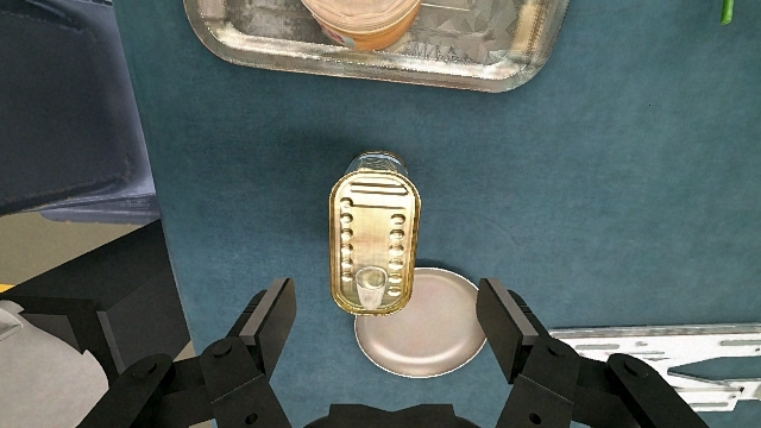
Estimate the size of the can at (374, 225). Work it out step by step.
True size ≈ 12.3 cm
Opposite edges: (374, 149), (374, 315)
Apparent size = 315 - 149 = 166 px
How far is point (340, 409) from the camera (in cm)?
6.9
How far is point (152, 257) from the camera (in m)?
0.409
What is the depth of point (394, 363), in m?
0.310
